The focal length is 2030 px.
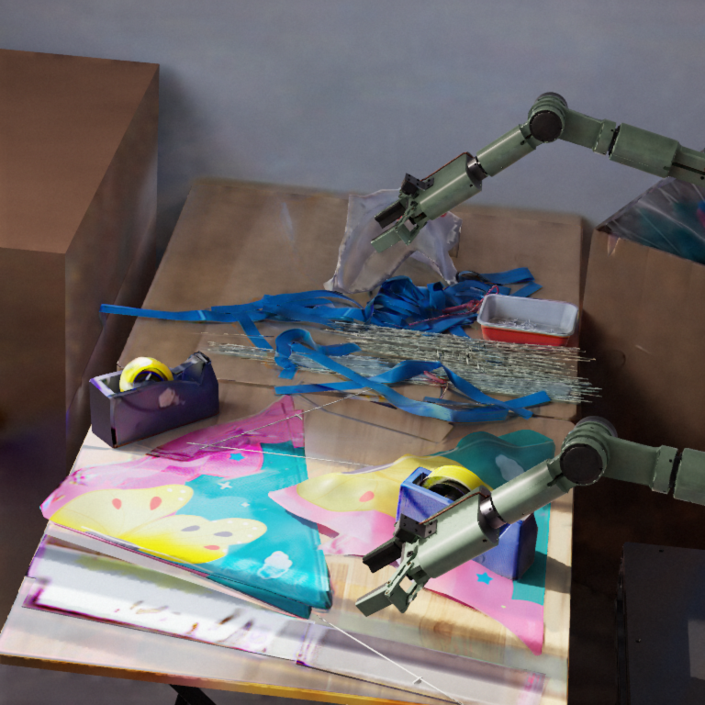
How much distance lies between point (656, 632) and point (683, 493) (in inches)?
30.09

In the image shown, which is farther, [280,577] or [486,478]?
[486,478]

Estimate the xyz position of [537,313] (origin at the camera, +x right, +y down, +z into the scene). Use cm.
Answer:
(33.0, -7.0, 362.0)

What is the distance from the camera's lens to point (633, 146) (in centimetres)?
314.6

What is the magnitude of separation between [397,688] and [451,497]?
0.357 metres

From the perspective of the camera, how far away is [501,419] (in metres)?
3.332

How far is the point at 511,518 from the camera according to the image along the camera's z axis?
7.976 ft

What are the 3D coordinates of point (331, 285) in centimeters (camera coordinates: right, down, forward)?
(-3.7, -12.0, 366.1)

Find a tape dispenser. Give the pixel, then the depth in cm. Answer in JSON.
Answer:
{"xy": [177, 397], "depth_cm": 322.9}

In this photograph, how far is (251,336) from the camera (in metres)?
3.525

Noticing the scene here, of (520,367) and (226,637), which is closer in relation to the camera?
(226,637)

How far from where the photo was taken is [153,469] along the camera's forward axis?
10.292ft

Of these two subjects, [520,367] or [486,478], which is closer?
[486,478]

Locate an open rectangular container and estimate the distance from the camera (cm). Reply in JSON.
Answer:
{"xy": [555, 319], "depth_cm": 361.7}

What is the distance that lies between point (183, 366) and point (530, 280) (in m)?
0.796

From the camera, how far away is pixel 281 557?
2.955 m

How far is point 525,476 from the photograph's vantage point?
2420 mm

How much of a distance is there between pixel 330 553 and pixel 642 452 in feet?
2.292

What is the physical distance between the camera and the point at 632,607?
315.9 cm
